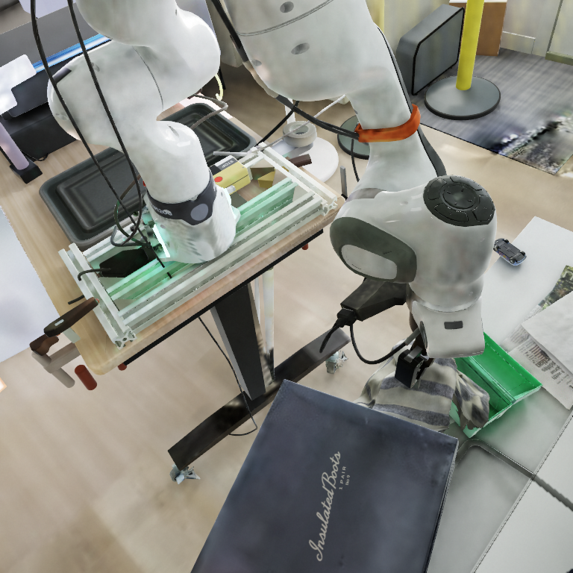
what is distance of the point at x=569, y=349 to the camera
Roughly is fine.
About 3ft
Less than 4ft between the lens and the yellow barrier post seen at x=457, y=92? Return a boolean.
False
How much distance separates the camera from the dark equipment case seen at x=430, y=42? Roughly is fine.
About 7ft
